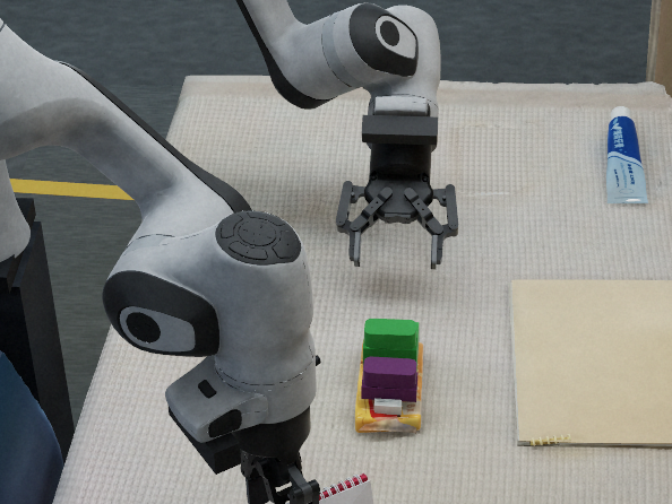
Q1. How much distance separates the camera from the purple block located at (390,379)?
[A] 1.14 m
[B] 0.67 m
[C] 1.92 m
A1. C

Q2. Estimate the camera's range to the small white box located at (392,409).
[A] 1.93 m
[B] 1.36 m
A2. A

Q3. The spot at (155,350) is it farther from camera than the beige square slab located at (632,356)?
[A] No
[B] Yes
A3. A

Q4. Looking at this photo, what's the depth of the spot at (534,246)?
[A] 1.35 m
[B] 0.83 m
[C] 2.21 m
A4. C

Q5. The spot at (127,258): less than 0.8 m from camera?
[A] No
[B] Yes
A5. A

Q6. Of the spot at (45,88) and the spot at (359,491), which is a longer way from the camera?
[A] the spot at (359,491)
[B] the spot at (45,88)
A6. A

